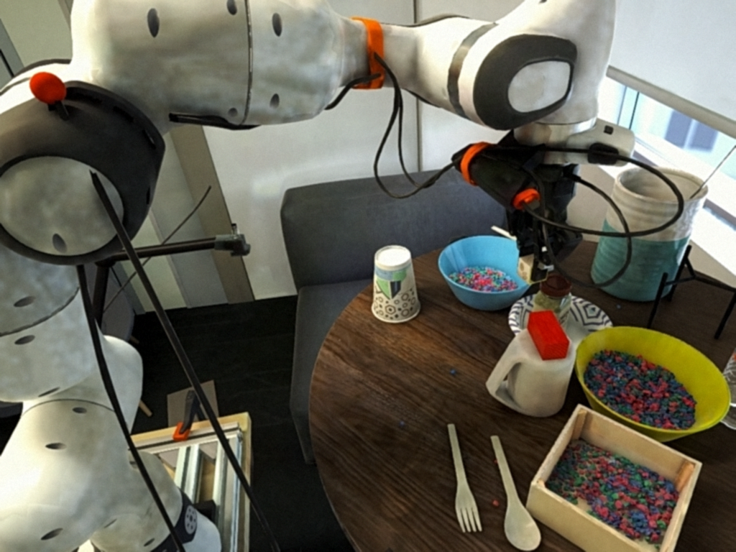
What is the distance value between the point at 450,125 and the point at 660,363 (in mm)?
1658

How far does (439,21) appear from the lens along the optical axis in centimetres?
50.8

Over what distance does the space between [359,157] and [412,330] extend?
4.953 feet

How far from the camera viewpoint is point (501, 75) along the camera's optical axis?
0.424m

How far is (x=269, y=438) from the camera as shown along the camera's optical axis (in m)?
1.849

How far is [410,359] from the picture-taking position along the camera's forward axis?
742 millimetres

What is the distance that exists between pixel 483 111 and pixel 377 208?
57.72 inches

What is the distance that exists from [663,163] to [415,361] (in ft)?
4.552

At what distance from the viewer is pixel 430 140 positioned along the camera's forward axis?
2134 millimetres

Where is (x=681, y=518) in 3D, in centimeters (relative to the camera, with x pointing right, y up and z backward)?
(30.9, -23.9, -45.7)

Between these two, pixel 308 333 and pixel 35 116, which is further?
pixel 308 333

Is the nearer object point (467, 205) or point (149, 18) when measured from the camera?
point (149, 18)

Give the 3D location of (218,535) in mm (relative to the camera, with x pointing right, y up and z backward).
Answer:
(-237, -413, -737)

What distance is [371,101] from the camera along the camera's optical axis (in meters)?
2.012

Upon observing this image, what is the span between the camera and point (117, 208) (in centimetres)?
30.0

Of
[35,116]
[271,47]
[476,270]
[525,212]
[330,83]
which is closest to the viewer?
[35,116]

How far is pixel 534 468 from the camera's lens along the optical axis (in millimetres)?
577
